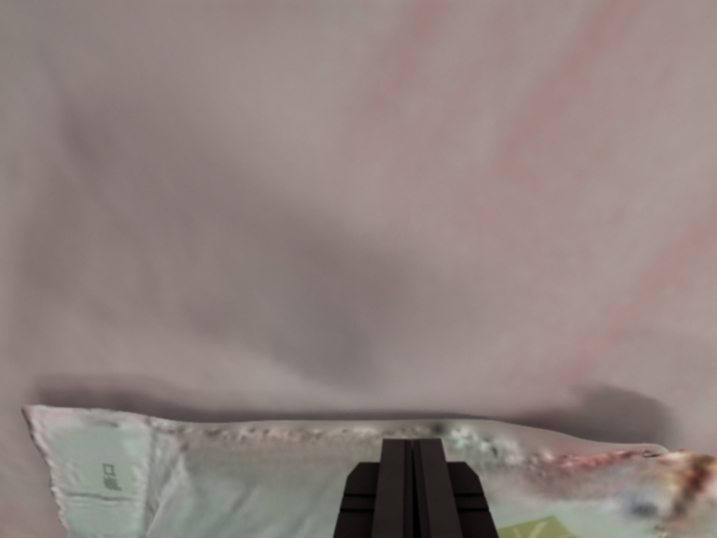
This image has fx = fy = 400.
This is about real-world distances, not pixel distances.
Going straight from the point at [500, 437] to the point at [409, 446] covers 5 centimeters.
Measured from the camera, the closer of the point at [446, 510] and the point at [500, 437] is the point at [446, 510].
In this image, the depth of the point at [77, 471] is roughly 15 centimeters.
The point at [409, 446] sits 9 centimeters from the camera.
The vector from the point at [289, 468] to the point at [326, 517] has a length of 2 centimeters.
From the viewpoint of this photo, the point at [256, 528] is 12 centimeters away.
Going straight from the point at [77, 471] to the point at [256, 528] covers 7 centimeters.
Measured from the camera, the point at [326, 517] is 12 centimeters away.
